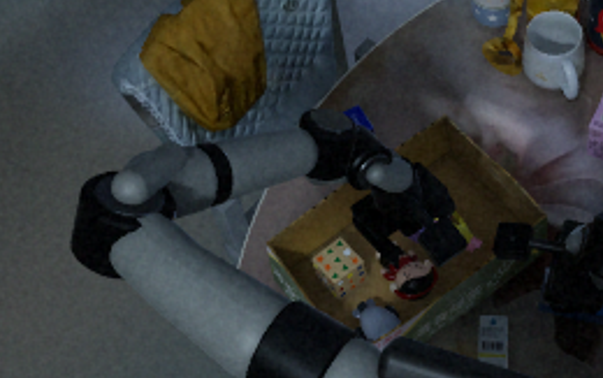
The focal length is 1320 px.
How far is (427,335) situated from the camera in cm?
169.1

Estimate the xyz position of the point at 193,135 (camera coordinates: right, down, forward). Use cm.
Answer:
(-15.9, -7.9, 195.4)

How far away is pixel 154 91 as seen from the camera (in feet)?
6.147

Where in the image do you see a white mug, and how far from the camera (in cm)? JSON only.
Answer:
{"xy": [553, 61], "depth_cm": 180.9}

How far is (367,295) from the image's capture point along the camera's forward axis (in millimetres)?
1749

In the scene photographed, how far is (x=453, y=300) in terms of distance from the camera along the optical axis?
1.655m

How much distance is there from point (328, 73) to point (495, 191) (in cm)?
42.2

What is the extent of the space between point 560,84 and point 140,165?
83.3cm

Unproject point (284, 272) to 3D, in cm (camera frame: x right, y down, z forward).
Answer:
(-2.2, 10.6, 169.5)

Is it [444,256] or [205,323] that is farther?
[444,256]

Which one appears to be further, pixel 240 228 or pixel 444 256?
pixel 240 228

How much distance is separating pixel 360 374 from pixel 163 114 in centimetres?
88.9

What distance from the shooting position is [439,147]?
5.954 ft

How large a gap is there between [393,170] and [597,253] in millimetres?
239

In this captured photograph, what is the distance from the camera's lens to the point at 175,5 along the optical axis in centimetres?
188.3

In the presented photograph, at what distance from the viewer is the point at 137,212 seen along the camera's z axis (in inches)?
46.78

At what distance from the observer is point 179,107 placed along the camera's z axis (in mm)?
1914

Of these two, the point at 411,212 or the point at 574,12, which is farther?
the point at 574,12

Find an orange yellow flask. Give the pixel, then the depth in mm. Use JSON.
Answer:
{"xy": [536, 3], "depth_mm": 1865}
